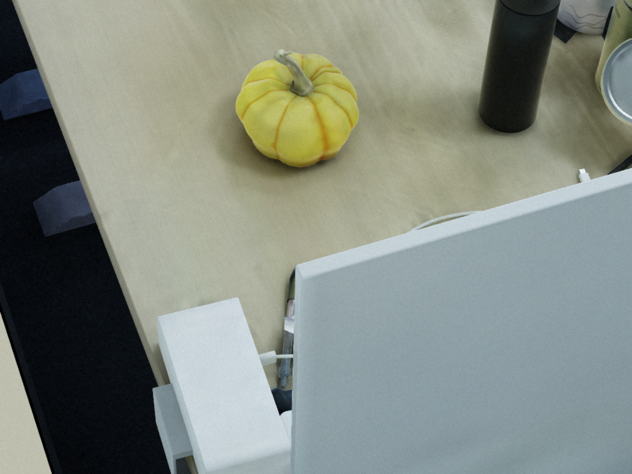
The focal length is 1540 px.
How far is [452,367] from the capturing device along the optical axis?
1.110m

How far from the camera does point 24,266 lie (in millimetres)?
2539

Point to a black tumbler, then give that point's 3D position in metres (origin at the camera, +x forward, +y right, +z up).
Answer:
[519, 33], at (1.530, 0.203, 0.203)

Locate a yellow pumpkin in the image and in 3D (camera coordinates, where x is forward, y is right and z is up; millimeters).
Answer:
(292, 113), at (1570, -24, 126)

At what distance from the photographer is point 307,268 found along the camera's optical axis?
95.9 cm

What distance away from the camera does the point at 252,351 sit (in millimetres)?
1406

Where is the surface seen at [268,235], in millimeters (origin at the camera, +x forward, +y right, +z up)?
(1560, -48, 2)

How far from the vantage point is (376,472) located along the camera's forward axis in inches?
46.97

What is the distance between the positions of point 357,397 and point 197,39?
732mm

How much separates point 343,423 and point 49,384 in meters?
1.365

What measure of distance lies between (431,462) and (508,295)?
21.0 centimetres

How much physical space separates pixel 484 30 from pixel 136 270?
1.657ft

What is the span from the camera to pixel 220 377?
1.388m

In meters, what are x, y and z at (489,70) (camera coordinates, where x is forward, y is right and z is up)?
(1.597, 0.180, 0.173)

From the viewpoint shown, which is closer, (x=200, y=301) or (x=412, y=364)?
(x=412, y=364)

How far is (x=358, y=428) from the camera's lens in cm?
112.8

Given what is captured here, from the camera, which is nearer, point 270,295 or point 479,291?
point 479,291

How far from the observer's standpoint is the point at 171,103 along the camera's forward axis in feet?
5.457

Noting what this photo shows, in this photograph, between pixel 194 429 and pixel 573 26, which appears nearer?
pixel 194 429
